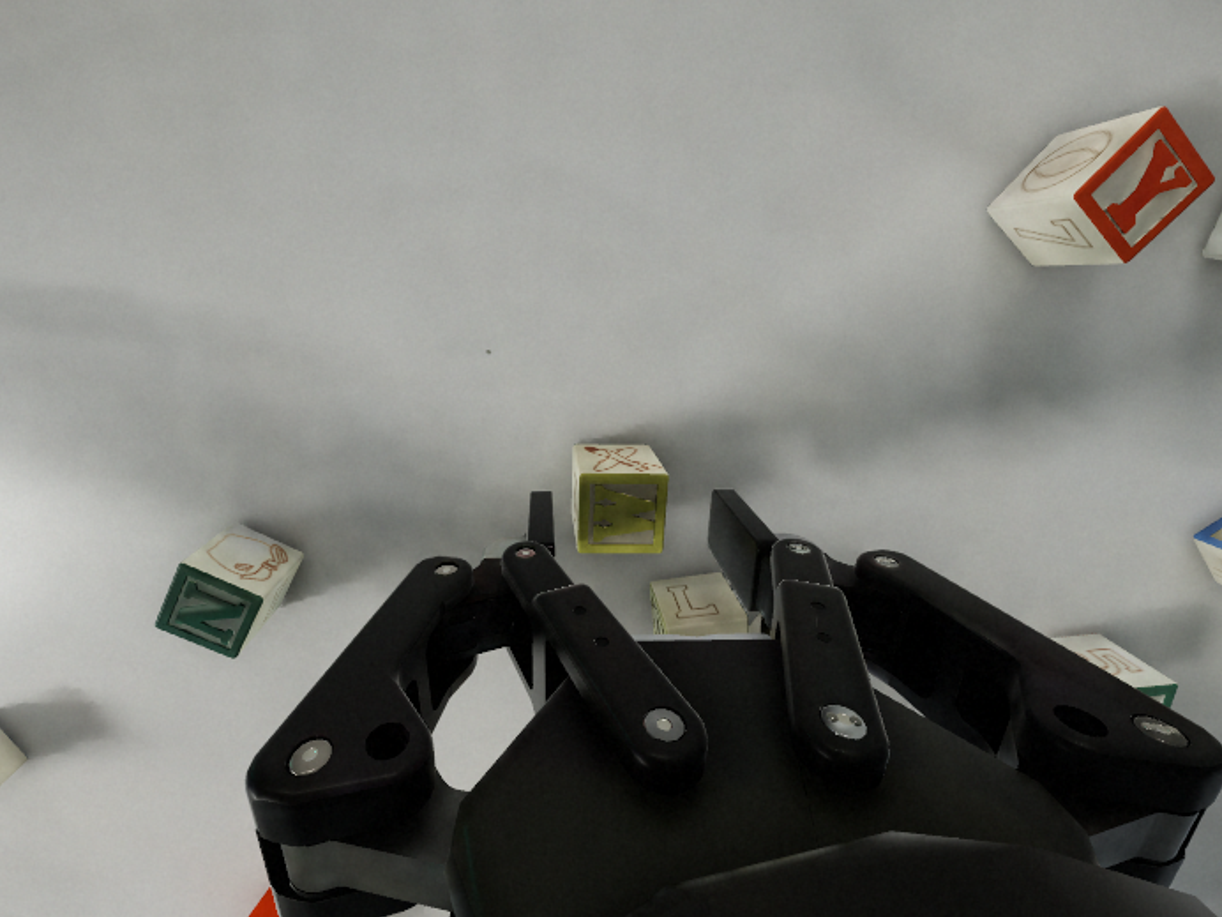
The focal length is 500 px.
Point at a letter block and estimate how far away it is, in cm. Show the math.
Pixel: (611, 502)
Opposite edges: (620, 445), (620, 553)
Apparent size = 553 - 445 = 108 px
Physical size ≈ 3.9 cm
Depth = focal length * physical size / apparent size = 500 * 3.9 / 108 = 18.1 cm
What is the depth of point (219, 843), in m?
0.246
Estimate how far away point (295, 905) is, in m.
0.069
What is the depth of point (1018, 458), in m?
0.199
